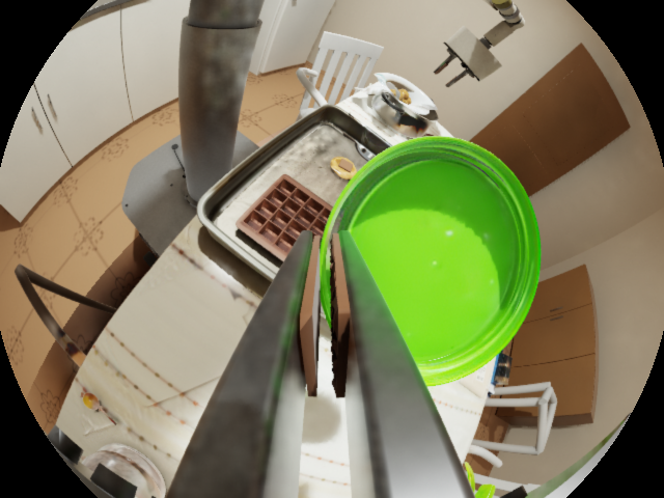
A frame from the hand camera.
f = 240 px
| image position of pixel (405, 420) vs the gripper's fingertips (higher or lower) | lower |
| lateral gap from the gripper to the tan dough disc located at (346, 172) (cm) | right: 3.7 |
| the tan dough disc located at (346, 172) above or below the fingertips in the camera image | above |
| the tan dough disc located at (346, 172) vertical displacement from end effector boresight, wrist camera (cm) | up: 2.5 |
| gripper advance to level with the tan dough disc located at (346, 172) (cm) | 40.5 |
